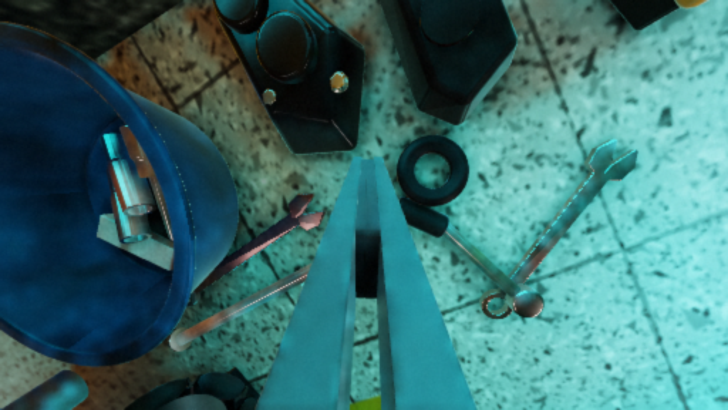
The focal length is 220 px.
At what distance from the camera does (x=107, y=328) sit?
0.196m

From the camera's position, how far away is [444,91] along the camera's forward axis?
0.150m

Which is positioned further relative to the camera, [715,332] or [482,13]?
[715,332]

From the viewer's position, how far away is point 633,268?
0.191 m

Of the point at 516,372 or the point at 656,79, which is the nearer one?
the point at 656,79

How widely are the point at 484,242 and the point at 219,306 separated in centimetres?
30.0

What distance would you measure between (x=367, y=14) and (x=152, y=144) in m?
0.182

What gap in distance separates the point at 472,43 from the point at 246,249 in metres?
0.261

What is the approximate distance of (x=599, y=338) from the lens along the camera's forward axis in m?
0.207

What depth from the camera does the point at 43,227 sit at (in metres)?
0.220

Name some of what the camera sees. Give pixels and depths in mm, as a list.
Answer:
- dark ring [415,192]: 183 mm
- big spanner [238,258]: 239 mm
- axle [286,284]: 226 mm
- ratchet [425,217]: 187 mm

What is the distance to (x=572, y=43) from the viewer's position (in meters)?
0.167

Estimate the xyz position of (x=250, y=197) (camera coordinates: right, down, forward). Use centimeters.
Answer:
(-11.7, -0.8, 23.0)

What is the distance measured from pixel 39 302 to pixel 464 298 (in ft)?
1.272

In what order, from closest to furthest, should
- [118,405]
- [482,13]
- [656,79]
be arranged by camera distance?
[482,13] < [656,79] < [118,405]

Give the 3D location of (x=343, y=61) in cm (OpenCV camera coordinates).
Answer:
(-1.4, -9.9, 15.5)

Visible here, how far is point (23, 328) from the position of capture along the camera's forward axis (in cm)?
18.4

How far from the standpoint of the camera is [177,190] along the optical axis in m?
0.135
